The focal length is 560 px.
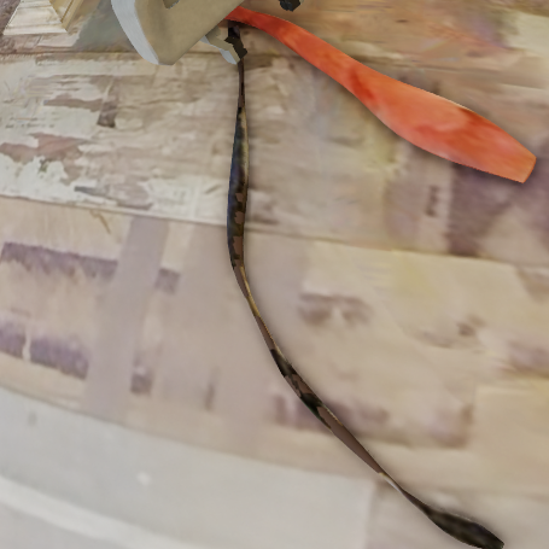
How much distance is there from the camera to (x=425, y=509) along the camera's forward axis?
36.1 centimetres

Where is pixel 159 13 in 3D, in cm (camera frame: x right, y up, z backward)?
(-9.0, 18.6, -37.5)

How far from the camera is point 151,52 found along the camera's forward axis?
390 mm

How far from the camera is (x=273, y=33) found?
495 mm

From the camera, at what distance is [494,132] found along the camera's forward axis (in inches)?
16.50

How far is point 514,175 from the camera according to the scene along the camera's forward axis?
40.9 centimetres

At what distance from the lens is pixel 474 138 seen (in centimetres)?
41.9

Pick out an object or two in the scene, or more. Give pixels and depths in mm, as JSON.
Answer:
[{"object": "long dark curved strip", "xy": [315, 406], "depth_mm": 397}, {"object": "long orange-red strip", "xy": [473, 140], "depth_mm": 418}]

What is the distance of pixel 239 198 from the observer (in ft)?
1.488

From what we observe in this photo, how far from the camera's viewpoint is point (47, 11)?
0.573 metres
